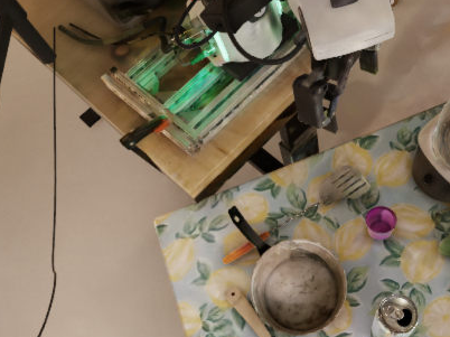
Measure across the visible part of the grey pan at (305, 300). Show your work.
Real size ≈ 14.5 cm
Edges: (250, 275), (333, 253)
Apparent size = sqrt((333 - 250)^2 + (275 - 253)^2) = 86 px
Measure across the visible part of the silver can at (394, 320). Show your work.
Real size ≈ 5.5 cm
Edges: (375, 314), (415, 327)
Apparent size = sqrt((415 - 375)^2 + (327 - 314)^2) = 42 px
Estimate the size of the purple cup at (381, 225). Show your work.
Real size ≈ 5.8 cm
Edges: (381, 206), (381, 239)
Apparent size = 239 - 206 = 33 px
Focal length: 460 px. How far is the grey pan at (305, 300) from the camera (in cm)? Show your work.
Distance = focal length * real size / apparent size = 460 * 14.5 / 86 = 77.6 cm
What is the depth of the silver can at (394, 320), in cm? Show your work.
Distance = focal length * real size / apparent size = 460 * 5.5 / 42 = 60.2 cm
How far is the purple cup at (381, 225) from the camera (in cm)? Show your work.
Distance = focal length * real size / apparent size = 460 * 5.8 / 33 = 80.8 cm
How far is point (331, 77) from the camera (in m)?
0.463
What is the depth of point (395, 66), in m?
1.905
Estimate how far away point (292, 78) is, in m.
0.931
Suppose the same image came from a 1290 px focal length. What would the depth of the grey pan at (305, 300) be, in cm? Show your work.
Distance = focal length * real size / apparent size = 1290 * 14.5 / 86 = 217.5 cm
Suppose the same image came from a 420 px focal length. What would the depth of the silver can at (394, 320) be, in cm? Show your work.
Distance = focal length * real size / apparent size = 420 * 5.5 / 42 = 55.0 cm
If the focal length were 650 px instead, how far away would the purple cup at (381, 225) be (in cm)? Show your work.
Distance = focal length * real size / apparent size = 650 * 5.8 / 33 = 114.2 cm
